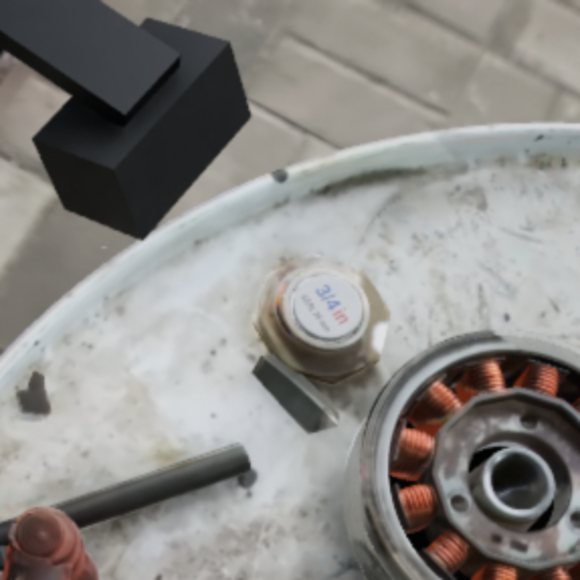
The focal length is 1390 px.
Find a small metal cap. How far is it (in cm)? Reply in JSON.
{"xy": [310, 308], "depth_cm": 53.1}
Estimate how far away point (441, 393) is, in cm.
48.9
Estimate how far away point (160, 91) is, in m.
0.300
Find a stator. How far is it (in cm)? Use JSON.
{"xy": [520, 538], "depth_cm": 47.9}
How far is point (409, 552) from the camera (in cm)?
46.8
